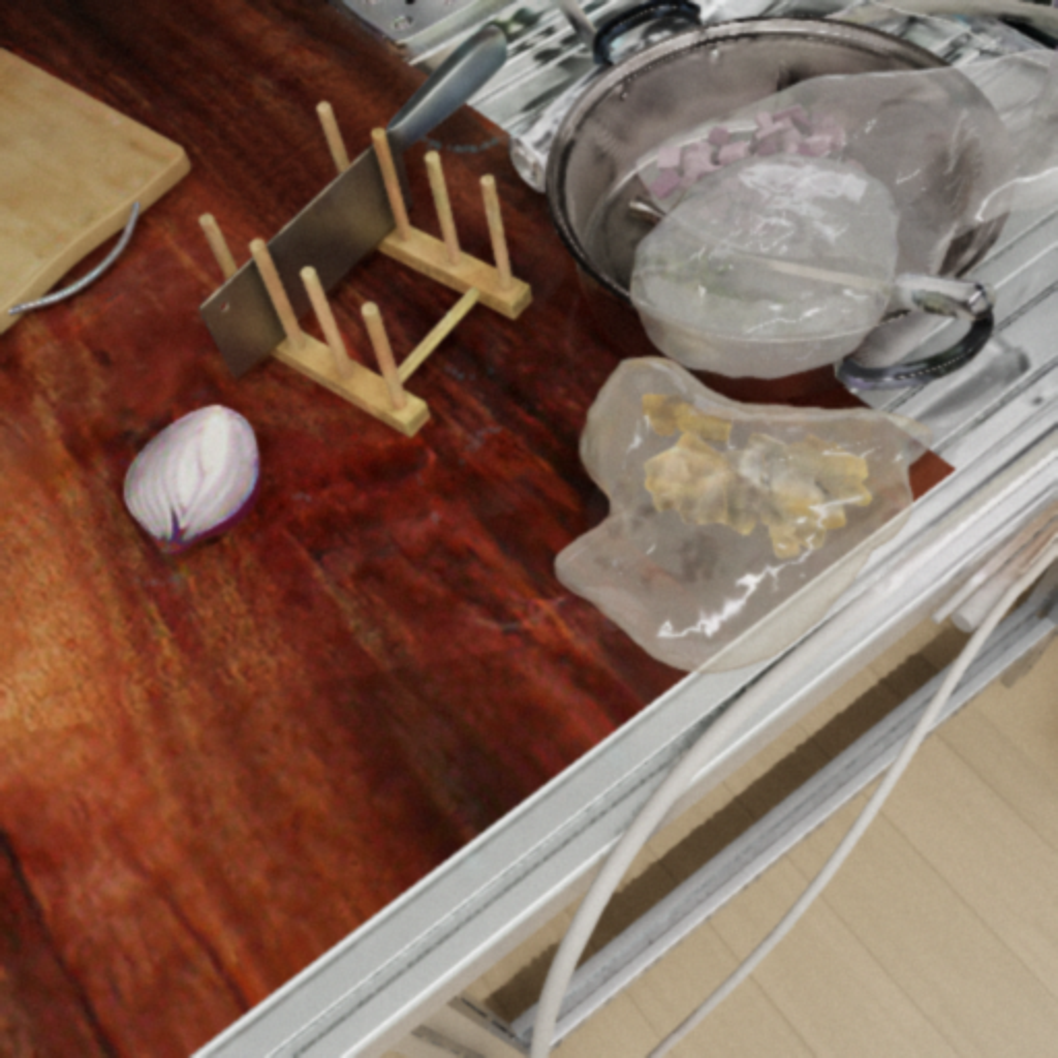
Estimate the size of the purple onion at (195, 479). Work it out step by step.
Physical span ≈ 8.3 cm
Edges: (136, 519), (256, 439)
Apparent span = √((256 − 136)² + (519 − 439)²) = 144 px
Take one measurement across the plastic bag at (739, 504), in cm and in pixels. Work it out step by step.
Physical span ≈ 15.3 cm
Edges: (699, 673), (763, 405)
Apparent span = √((763 − 699)² + (673 − 405)²) = 276 px
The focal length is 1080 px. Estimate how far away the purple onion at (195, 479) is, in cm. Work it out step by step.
Depth = focal length × physical span / apparent span = 1080 × 8.3 / 144 = 62.2 cm
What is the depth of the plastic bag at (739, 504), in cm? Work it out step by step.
Depth = focal length × physical span / apparent span = 1080 × 15.3 / 276 = 59.9 cm
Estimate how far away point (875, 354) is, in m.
0.638
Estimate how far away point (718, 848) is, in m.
1.271
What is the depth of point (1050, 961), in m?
1.174
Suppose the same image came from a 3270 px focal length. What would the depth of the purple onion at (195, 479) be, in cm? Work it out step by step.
Depth = focal length × physical span / apparent span = 3270 × 8.3 / 144 = 188.5 cm
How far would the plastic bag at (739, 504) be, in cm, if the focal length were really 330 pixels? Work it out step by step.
Depth = focal length × physical span / apparent span = 330 × 15.3 / 276 = 18.3 cm
